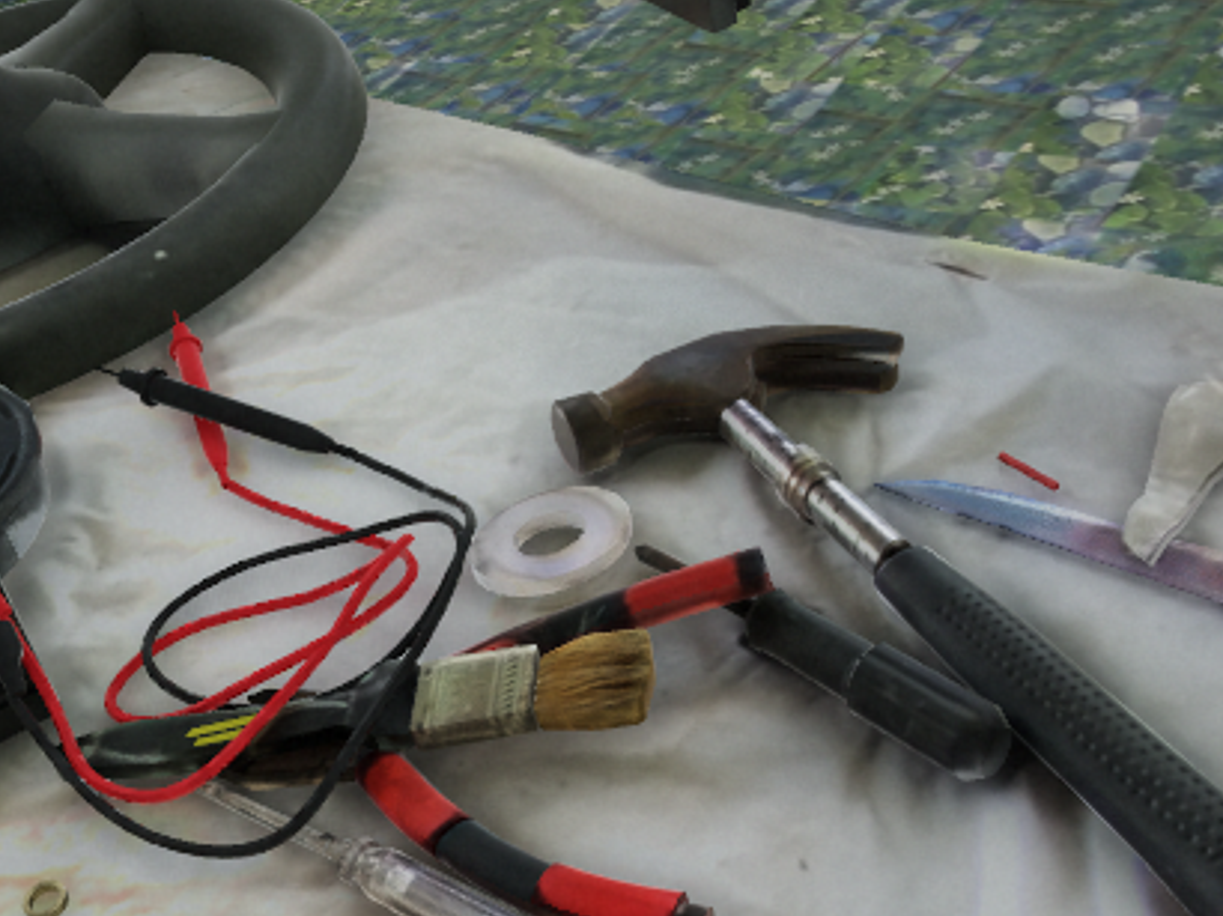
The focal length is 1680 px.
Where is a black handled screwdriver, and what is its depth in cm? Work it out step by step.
Pixel: (970, 723)
Endpoints: (849, 709), (885, 644)
Span in the image = sqrt((885 - 849)^2 + (709 - 644)^2) = 74 px
Actual span ≈ 1.9 cm
Distance = focal length * actual span / span in the image = 1680 * 1.9 / 74 = 43.1 cm
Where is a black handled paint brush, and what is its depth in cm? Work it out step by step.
Pixel: (586, 675)
Endpoints: (385, 707), (656, 674)
Span in the image = sqrt((656 - 385)^2 + (707 - 674)^2) = 273 px
Actual span ≈ 7.4 cm
Distance = focal length * actual span / span in the image = 1680 * 7.4 / 273 = 45.5 cm
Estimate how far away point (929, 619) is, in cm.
43.9
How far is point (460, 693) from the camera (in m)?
0.450
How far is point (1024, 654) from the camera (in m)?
0.418
